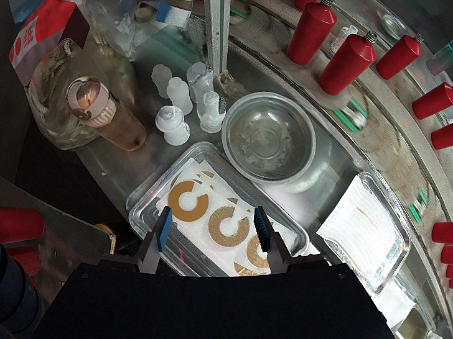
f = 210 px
Prompt: Robot, how far are your fingertips from the white bottle at (x=174, y=120), in cm?
Response: 22.9 cm

Prompt: What forward distance along the tool axis separates the fingertips from the brownish bottle at (x=98, y=102), in cm?
Response: 9.4 cm

Prompt: How far off are the gripper fingertips from the whitish bottle at (x=211, y=123), in cm?
Response: 24.4 cm

Prompt: gap between jaw tips and the metal bowl at (x=267, y=140), in cm?
Response: 30.1 cm

Prompt: Would you need to slide right to line up with the mottled gold open ring at (x=251, y=249)?
Response: Yep

Prompt: Quick check: fingertips to the metal tray at (x=142, y=223), along the approach axis, how far, in cm?
Response: 18.6 cm

Prompt: How far forward must the end effector still travel before its fingertips come level with point (x=188, y=74), in cm?
Response: 24.7 cm

